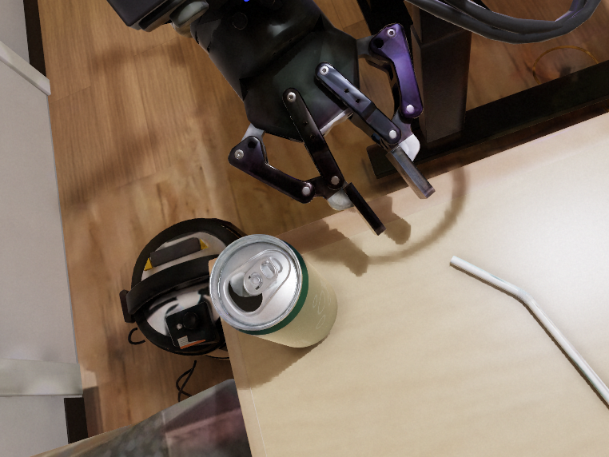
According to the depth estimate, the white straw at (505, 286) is 0.337 m from the camera.
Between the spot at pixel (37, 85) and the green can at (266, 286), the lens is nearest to the green can at (266, 286).
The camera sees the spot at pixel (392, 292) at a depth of 0.360 m.
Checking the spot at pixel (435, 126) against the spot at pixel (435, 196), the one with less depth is the spot at pixel (435, 196).
